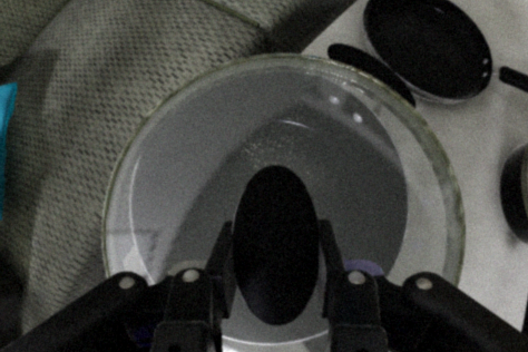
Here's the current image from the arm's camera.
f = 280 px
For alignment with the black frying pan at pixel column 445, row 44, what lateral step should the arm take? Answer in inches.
right 9.7
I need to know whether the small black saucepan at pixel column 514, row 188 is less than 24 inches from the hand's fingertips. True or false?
true
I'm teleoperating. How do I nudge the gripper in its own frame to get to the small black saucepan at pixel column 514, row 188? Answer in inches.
right 11.1, then down 1.3, then forward 5.6
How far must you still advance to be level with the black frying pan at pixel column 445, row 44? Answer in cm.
29.0
